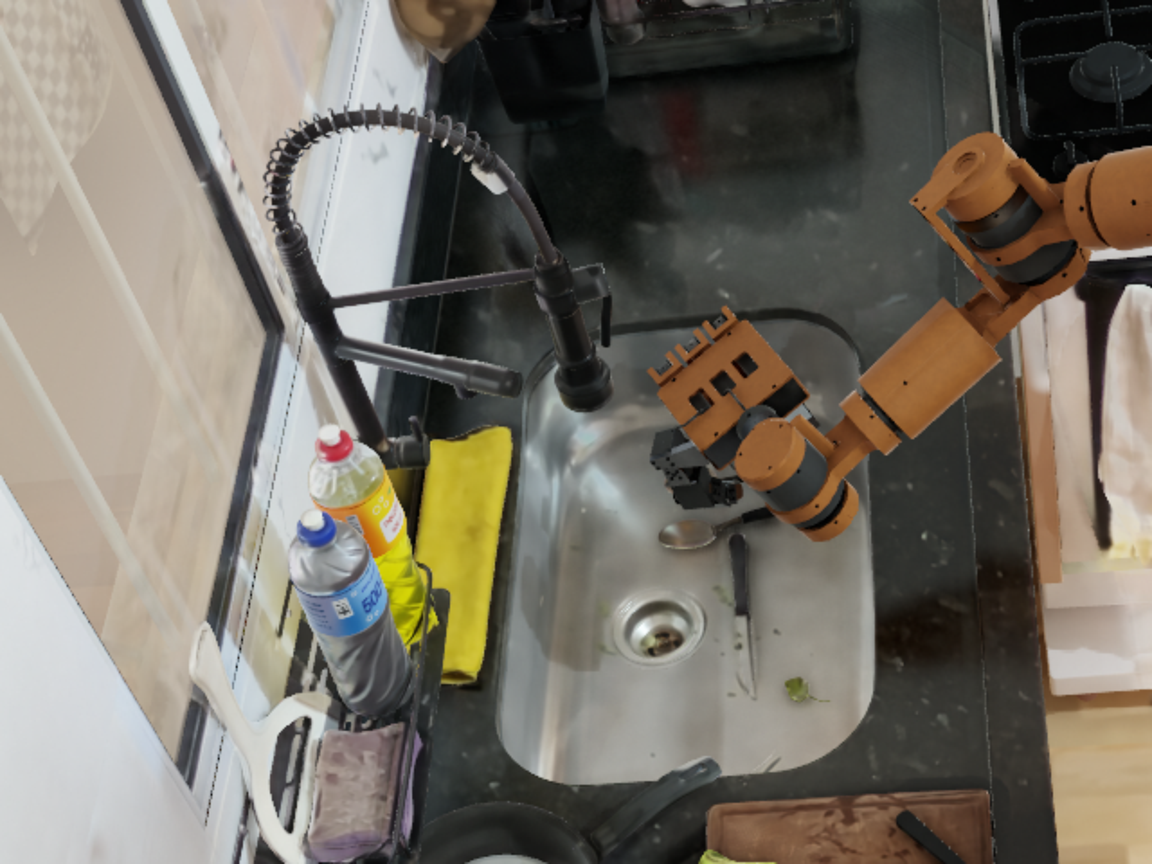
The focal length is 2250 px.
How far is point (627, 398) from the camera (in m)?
2.452
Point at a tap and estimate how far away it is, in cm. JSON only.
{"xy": [337, 350], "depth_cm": 199.1}
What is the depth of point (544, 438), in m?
2.392
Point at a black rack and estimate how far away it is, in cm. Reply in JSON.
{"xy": [422, 713], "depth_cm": 185.3}
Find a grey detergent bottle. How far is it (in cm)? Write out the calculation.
Location: (355, 647)
Edges: (311, 627), (388, 594)
Size in pixels = sqrt((388 - 311)^2 + (627 - 594)^2) = 84 px
Actual size: about 6.6 cm
Distance from the camera = focal length * actual size / size in pixels = 2250 * 6.6 / 84 = 176.8 cm
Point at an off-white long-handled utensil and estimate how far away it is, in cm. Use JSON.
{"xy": [323, 713], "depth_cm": 185.5}
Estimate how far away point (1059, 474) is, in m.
2.627
